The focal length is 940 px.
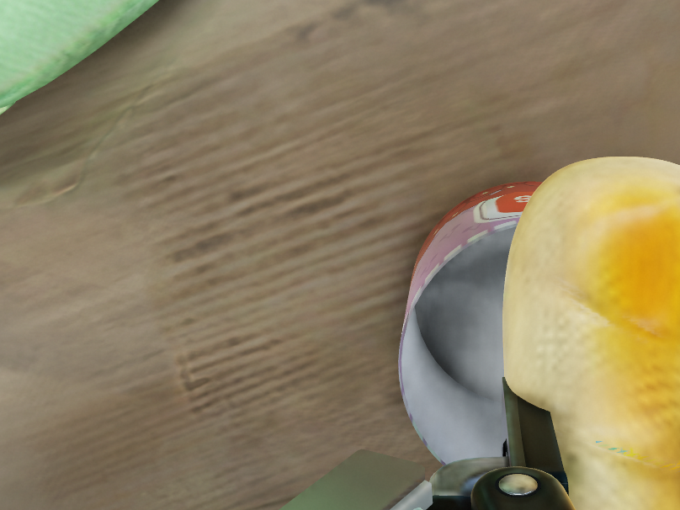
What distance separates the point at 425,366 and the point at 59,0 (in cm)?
12.3

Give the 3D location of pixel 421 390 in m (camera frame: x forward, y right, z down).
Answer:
(0.225, 0.019, 0.032)

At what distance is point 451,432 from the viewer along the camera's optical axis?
8.82 inches

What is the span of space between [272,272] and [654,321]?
0.13 metres

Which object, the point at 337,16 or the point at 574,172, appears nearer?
the point at 574,172

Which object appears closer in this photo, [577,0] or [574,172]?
[574,172]

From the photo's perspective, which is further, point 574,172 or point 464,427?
point 464,427

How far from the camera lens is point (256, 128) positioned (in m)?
0.25

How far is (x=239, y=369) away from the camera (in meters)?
0.27

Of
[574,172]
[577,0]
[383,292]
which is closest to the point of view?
[574,172]

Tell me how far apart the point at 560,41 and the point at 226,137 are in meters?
0.09

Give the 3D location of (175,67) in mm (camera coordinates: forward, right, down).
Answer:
(247, -43, -49)

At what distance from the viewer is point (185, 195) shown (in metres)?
0.26

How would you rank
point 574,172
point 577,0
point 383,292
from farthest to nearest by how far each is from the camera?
point 383,292, point 577,0, point 574,172

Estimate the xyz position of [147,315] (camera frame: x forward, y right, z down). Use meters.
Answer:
(0.264, -0.052, 0.016)

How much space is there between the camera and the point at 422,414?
0.704ft

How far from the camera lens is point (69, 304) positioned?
0.871ft

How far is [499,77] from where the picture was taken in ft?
0.78

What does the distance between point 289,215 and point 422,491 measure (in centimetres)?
14.2

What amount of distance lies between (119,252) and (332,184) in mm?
61

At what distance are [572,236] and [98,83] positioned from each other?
0.15 meters

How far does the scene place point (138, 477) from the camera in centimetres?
27.6

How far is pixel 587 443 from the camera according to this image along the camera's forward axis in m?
0.15
